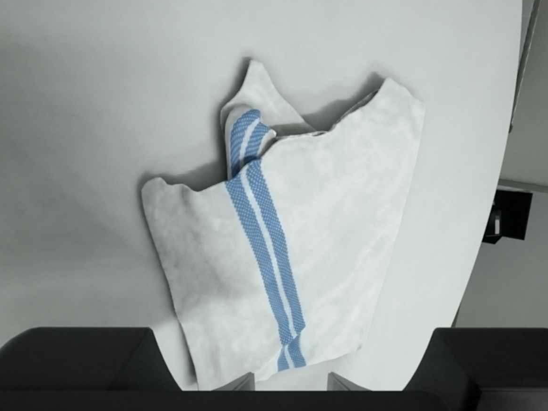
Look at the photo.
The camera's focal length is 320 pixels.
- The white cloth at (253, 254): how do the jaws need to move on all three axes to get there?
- left by 0.021 meters, up by 0.037 meters, forward by 0.052 meters
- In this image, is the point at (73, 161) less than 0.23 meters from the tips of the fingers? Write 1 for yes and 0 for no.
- 1
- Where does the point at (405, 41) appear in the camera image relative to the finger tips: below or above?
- above
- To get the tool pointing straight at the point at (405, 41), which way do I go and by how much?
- right by 0.096 meters, up by 0.155 meters
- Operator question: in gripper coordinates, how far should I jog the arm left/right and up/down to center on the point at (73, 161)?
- left by 0.082 meters, up by 0.099 meters
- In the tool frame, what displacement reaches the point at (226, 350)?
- left by 0.039 meters, down by 0.021 meters, forward by 0.039 meters
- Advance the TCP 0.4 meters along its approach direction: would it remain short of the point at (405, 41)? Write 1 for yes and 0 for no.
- 0
